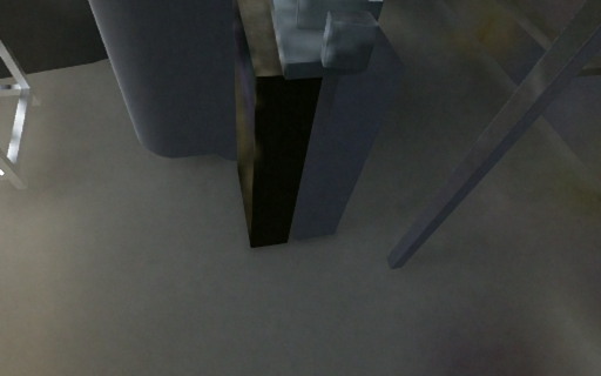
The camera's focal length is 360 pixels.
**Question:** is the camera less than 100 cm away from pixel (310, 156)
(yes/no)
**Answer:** Yes

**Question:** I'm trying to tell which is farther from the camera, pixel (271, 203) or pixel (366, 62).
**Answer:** Pixel (271, 203)

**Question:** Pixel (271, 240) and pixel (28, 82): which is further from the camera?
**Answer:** Pixel (28, 82)

